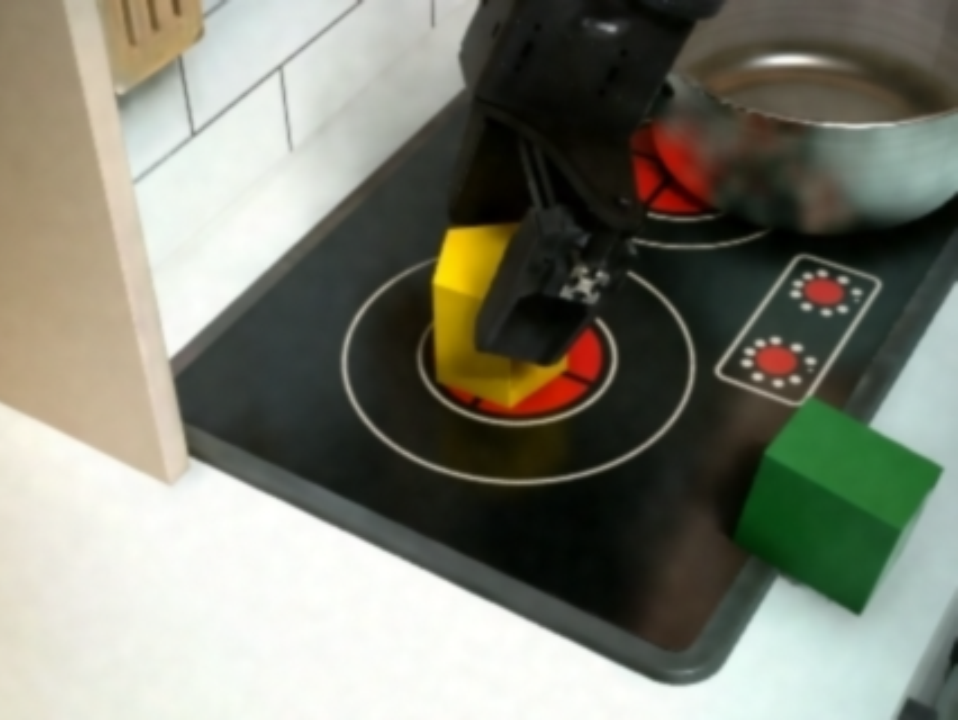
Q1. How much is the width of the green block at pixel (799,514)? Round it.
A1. 4 cm

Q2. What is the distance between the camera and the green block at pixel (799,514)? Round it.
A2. 39 cm

